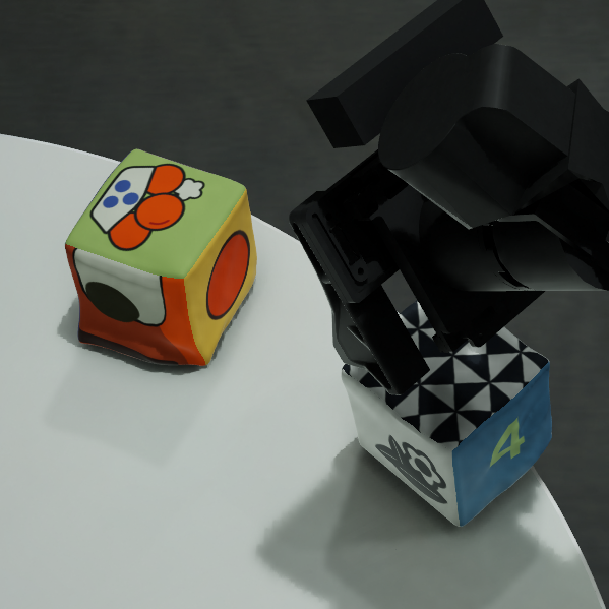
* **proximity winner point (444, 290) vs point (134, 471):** point (444, 290)
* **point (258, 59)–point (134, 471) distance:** 1.25 m
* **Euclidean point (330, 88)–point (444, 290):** 0.11 m
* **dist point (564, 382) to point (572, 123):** 1.26 m
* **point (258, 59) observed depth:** 2.55 m
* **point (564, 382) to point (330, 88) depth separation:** 1.18 m
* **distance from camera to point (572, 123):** 1.02 m
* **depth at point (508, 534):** 1.30 m
